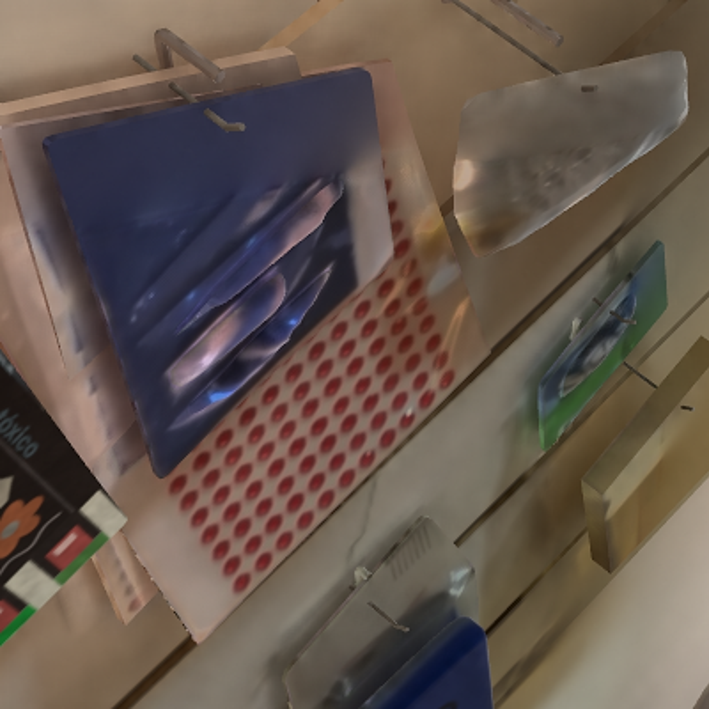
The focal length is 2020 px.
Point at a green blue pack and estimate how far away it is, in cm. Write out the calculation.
Location: (576, 374)
Endpoints: (538, 420), (665, 269)
Size in the image = sqrt((665 - 538)**2 + (420 - 269)**2) = 197 px
True size ~ 6.3 cm
Depth = focal length * true size / size in the image = 2020 * 6.3 / 197 = 64.6 cm
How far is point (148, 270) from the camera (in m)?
0.36
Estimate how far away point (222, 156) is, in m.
0.36
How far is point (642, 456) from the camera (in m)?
0.69
